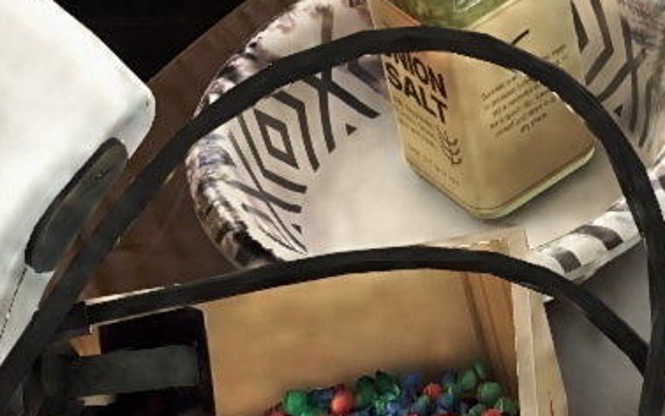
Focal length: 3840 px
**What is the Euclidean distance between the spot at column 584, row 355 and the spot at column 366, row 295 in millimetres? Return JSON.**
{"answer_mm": 74}

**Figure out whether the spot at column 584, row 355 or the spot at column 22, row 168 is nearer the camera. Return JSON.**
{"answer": "spot at column 22, row 168"}

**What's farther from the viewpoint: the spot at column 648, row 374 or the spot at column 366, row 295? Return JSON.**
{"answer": "spot at column 366, row 295"}

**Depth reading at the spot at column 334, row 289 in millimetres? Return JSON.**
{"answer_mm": 987}

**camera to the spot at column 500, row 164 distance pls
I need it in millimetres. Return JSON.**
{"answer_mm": 1057}

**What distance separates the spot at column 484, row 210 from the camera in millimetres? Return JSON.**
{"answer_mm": 1066}

